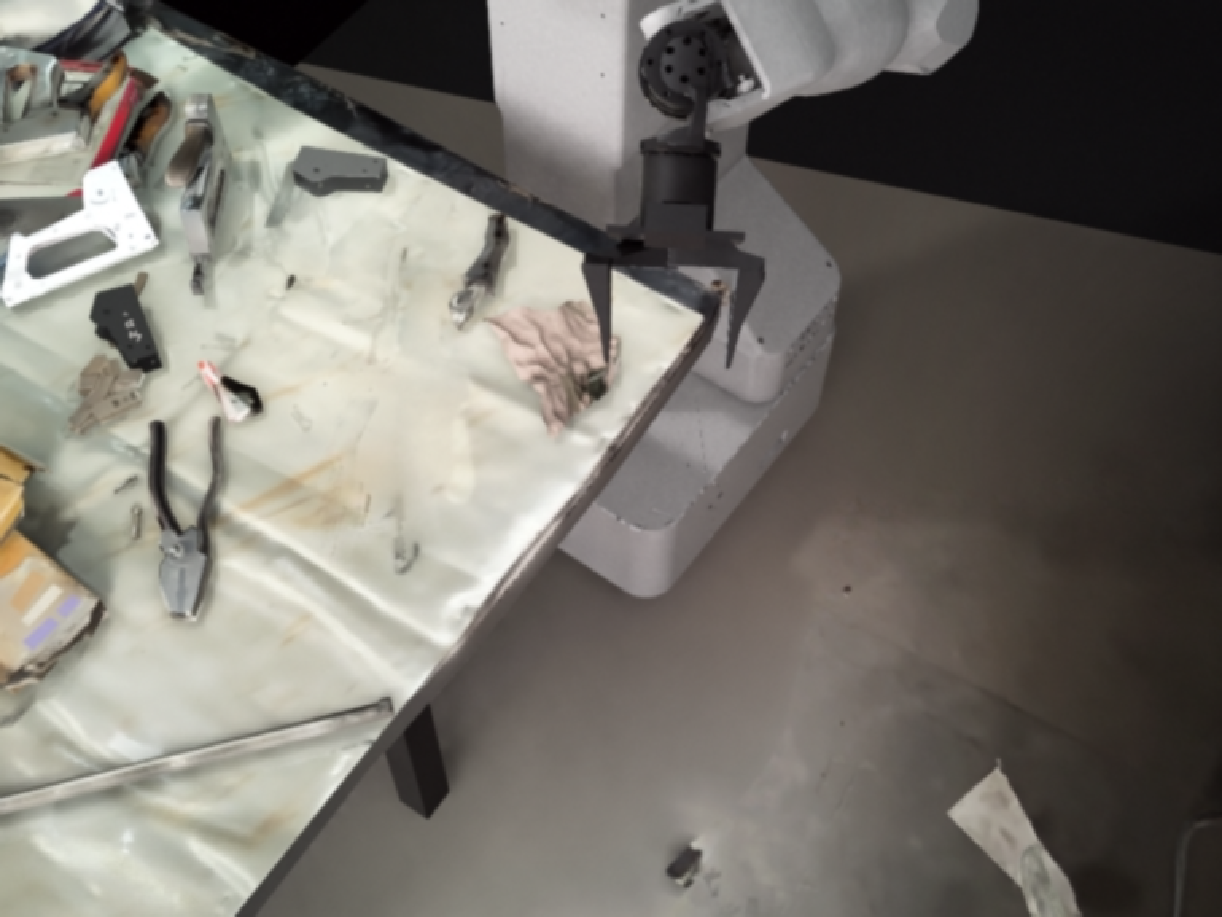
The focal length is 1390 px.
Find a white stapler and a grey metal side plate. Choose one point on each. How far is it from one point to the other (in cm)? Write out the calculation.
White stapler: at (116, 222), depth ≈ 139.5 cm
Grey metal side plate: at (334, 177), depth ≈ 148.2 cm
Difference in the image plane ≈ 21.1 cm
Depth difference = 148.2 - 139.5 = 8.7 cm
Distance = √(difference in the image plane² + depth difference²) = √(21.1² + 8.7²) = 22.8 cm
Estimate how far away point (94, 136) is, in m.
1.454
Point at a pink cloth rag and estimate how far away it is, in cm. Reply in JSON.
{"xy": [575, 331], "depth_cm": 136.4}
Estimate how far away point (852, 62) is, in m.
1.175
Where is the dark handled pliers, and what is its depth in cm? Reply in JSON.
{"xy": [179, 567], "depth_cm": 120.0}
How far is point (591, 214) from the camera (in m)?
1.654
